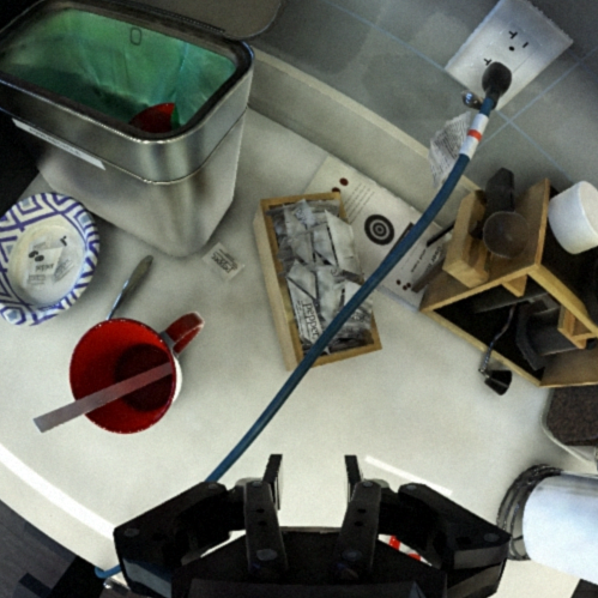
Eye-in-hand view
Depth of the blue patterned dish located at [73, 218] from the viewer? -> 35.0 centimetres
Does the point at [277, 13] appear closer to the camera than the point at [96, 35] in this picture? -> Yes
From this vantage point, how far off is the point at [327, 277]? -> 34.7 centimetres
